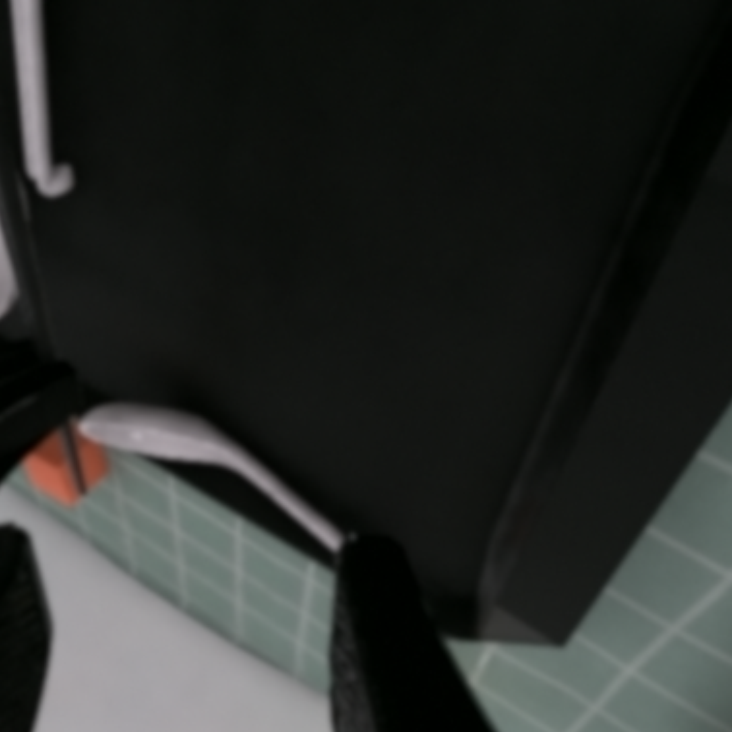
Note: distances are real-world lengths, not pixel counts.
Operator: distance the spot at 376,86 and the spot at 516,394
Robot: about 3.9 in
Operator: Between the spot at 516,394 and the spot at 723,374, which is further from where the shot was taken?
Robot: the spot at 516,394
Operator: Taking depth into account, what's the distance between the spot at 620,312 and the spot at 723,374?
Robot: about 1.0 in
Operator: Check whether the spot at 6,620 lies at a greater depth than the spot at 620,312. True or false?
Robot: false
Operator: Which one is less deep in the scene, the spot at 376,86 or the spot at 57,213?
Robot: the spot at 376,86
